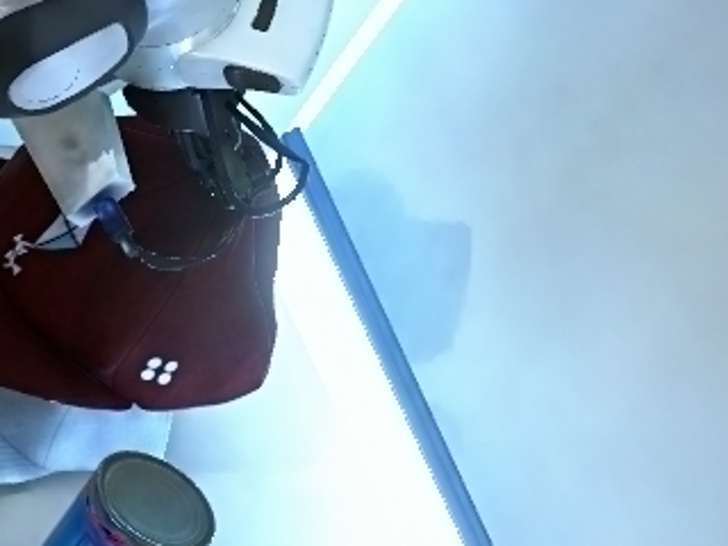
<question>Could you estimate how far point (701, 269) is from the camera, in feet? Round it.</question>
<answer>About 12 feet</answer>
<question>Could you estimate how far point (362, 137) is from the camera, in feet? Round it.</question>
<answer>About 12 feet</answer>
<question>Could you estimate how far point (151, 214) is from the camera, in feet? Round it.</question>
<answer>About 11 feet</answer>
